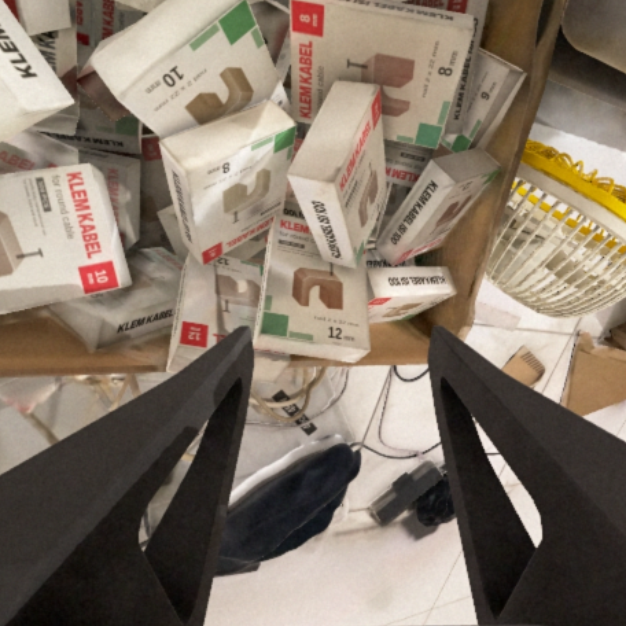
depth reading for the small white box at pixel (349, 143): 17.8 centimetres.
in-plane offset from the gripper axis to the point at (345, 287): 0.2 centimetres to the right / 6.0 centimetres down.
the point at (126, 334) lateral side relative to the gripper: Left.
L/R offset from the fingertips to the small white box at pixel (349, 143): 0.4 centimetres to the right.
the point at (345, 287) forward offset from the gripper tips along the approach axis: 11.7 centimetres.
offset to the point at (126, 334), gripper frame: 13.3 centimetres to the left / 7.7 centimetres down / 9.5 centimetres forward.
